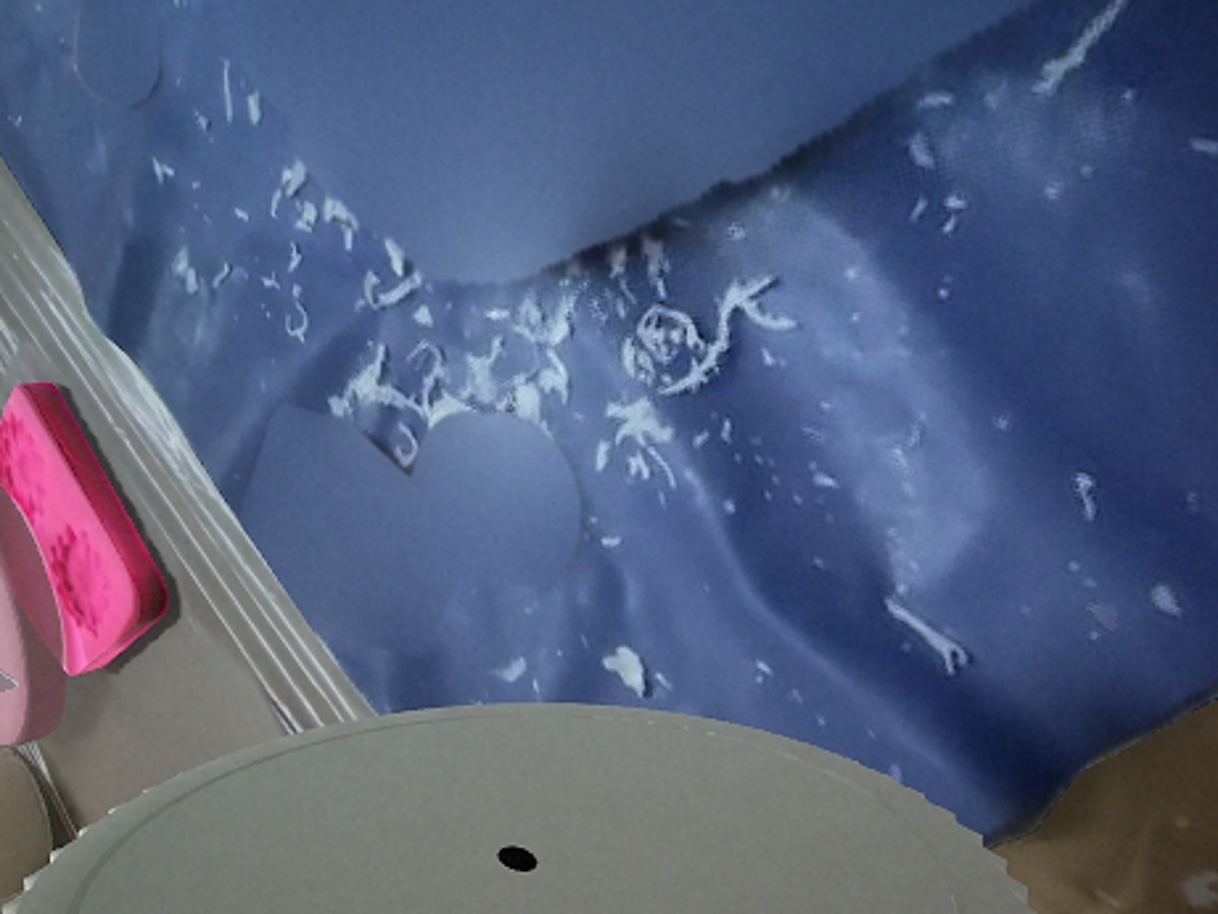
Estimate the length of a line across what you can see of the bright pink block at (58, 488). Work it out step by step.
Real span ≈ 8.5 cm
Edges: (16, 386), (124, 649)
Apparent span = √((124 − 16)² + (649 − 386)²) = 284 px
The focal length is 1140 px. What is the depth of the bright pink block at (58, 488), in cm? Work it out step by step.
Depth = focal length × real span / apparent span = 1140 × 8.5 / 284 = 34.1 cm
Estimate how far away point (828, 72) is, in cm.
17.2
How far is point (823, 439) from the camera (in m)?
0.182
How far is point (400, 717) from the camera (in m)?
0.139
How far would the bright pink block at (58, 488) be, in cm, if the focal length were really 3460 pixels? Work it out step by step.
Depth = focal length × real span / apparent span = 3460 × 8.5 / 284 = 103.6 cm
